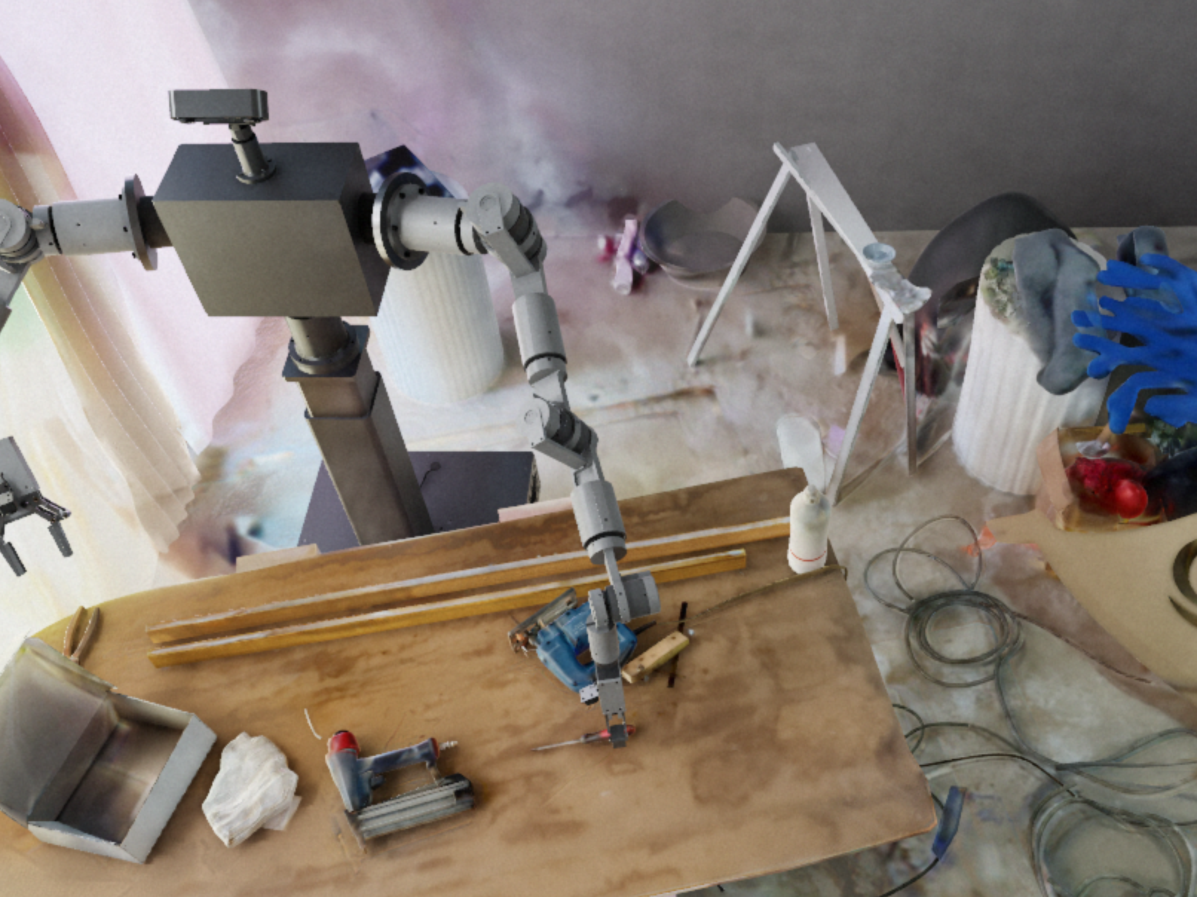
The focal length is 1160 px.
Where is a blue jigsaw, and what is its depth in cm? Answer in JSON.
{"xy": [553, 622], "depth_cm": 219.5}
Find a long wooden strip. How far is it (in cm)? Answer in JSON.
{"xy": [366, 620], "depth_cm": 222.0}
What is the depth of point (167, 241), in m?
2.058
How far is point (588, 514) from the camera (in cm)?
183.8
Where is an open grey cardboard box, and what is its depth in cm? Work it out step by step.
Location: (39, 772)
Edge pixels: (25, 828), (110, 683)
Apparent span = sqrt((110 - 25)^2 + (828 - 683)^2) = 168 px
Real span: about 28.7 cm
Distance from the camera = focal length * real span / apparent span = 1160 * 28.7 / 168 = 198.2 cm
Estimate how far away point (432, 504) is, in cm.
298.8
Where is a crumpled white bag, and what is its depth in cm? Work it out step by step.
Location: (239, 787)
Edge pixels: (234, 846), (273, 744)
Apparent span = sqrt((273 - 234)^2 + (846 - 744)^2) = 109 px
Real span: about 19.4 cm
Distance from the camera = focal length * real span / apparent span = 1160 * 19.4 / 109 = 206.5 cm
